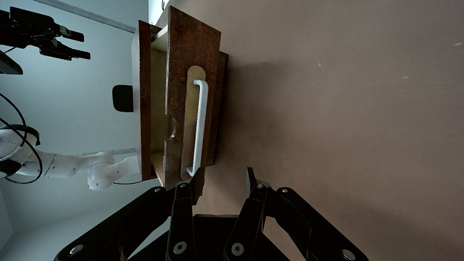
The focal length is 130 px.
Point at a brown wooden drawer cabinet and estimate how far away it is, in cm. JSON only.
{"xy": [173, 149], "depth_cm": 23.0}
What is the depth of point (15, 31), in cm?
31.5
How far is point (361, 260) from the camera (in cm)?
5.7
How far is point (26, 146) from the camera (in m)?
0.542
